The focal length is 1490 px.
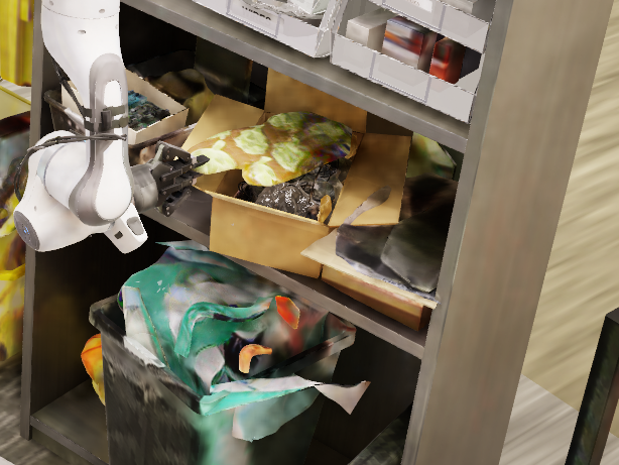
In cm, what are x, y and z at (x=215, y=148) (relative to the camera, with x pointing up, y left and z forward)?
(13.9, 15.7, 247.7)

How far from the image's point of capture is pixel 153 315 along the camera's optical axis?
2.710 metres

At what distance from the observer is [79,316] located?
3.126 m

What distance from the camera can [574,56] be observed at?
2341mm

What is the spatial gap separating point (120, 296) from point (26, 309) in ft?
1.136

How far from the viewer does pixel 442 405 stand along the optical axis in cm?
250.5

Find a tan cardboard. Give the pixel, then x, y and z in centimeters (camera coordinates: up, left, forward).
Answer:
(341,271), at (-6.3, -5.1, 239.3)

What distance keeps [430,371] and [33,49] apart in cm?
93.0

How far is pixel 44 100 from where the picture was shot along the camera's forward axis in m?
2.736

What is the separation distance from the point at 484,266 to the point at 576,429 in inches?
11.60

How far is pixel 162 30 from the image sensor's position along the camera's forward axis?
294.6 cm

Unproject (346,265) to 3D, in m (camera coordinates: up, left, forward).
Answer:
(-0.054, -0.059, 2.405)

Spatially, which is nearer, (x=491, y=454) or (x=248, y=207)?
(x=248, y=207)

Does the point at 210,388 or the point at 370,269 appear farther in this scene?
the point at 210,388

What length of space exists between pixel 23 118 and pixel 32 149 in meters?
0.877

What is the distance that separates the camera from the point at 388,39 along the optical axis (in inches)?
90.17

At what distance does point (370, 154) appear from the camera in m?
2.643

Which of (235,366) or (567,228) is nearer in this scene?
(235,366)
